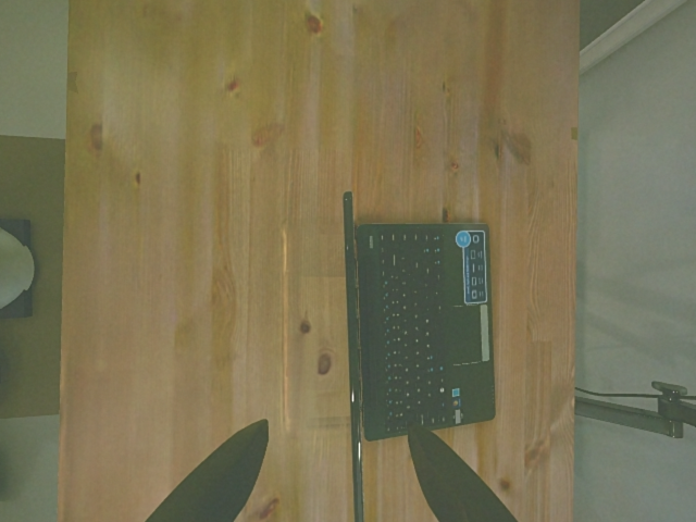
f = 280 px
The picture puts the spot at (8, 271) at a depth of 45.1 cm.
The black laptop near (407, 373) appears at a camera distance of 38.6 cm.
Of the spot at (543, 255) and the spot at (159, 92), the lower depth value goes to the spot at (159, 92).
The spot at (654, 162) sits 58.1 cm from the camera.
